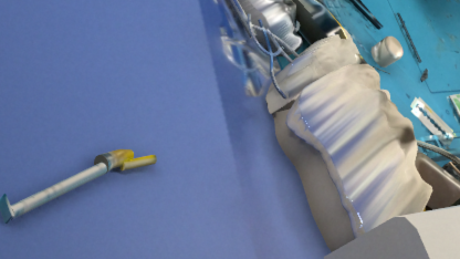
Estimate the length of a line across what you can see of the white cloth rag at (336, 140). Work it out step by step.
Real size ≈ 7.8 cm
Endpoints: (291, 162), (398, 112)
Size in the image = √((398 - 291)² + (162 - 112)²) = 118 px
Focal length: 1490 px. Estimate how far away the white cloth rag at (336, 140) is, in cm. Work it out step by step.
Depth = focal length × real size / size in the image = 1490 × 7.8 / 118 = 98.5 cm
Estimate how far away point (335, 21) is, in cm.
102.0
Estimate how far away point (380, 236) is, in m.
0.82
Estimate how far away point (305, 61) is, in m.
0.98
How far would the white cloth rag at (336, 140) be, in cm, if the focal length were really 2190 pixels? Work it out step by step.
Depth = focal length × real size / size in the image = 2190 × 7.8 / 118 = 144.8 cm
